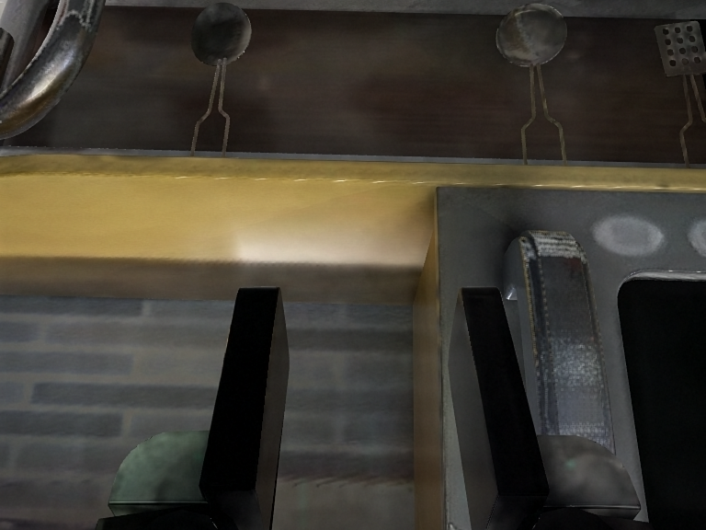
Query: distance camera the spot at (212, 239)
(Unit: centimeters)
Result: 27.7 centimeters
Query: What's the distance to the grey metal disc near (535, 35) from the camera position? (Unit: centimeters)
Result: 38.9 centimeters
Query: Which has the larger distance to the camera, the faucet near (79, 31) or the spot at (349, 335)?
Result: the spot at (349, 335)
Query: If I'm looking through this camera, how far away is the spot at (17, 236)? (Unit: centimeters)
Result: 28.0 centimeters
Query: Determine whether the spot at (110, 340) is located at a distance greater than 19 centimeters from the camera.
Result: yes
Query: What distance separates the spot at (271, 434) from the camera? (Unit: centimeters)
Result: 9.4 centimeters
Query: Tell me whether the spot at (217, 383) is closer to the camera than the spot at (568, 189).
Result: no
Query: What is the true 3D distance from the grey metal disc near (535, 35) to the spot at (349, 335)? (Unit: centimeters)
Result: 22.2 centimeters
